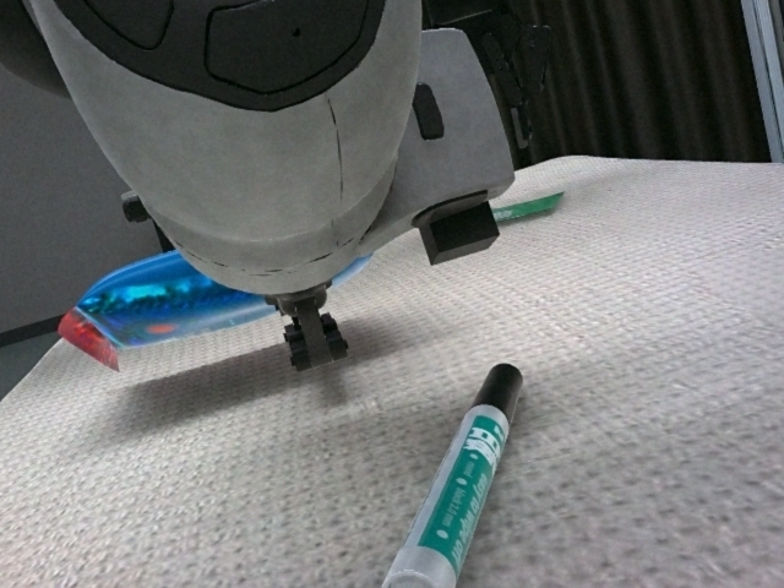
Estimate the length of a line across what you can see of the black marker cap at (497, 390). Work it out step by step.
Physical size ≈ 1.4 cm
Endpoints: (482, 384), (517, 399)
Size in the image = √((517 − 482)² + (399 − 384)²) = 38 px
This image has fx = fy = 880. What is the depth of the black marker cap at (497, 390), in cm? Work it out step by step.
Distance = focal length × physical size ÷ size in the image = 880 × 1.4 ÷ 38 = 32.4 cm
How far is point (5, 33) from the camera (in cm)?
21.4
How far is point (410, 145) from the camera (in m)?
0.305
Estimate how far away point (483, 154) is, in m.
0.314
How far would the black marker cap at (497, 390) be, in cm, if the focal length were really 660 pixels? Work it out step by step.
Distance = focal length × physical size ÷ size in the image = 660 × 1.4 ÷ 38 = 24.3 cm
